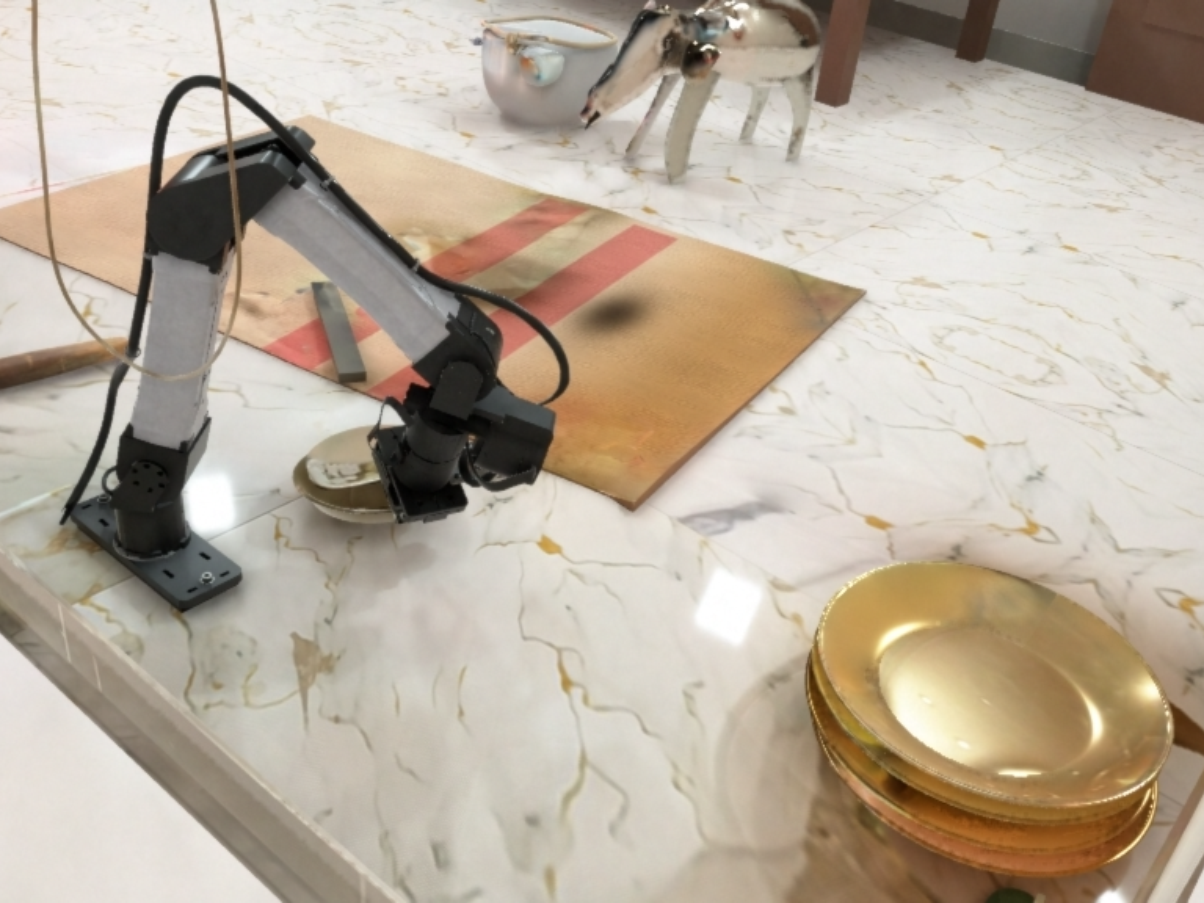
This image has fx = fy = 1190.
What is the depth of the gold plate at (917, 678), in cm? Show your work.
Real size: about 30.9 cm
Edge pixels: (821, 615), (1169, 754)
Size in the image = sqrt((1169 - 821)^2 + (754 - 615)^2) = 375 px
Distance = focal length * real size / size in the image = 1190 * 30.9 / 375 = 98.1 cm
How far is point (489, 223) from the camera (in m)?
1.968
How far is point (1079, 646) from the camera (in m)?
1.122
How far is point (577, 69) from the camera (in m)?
2.342
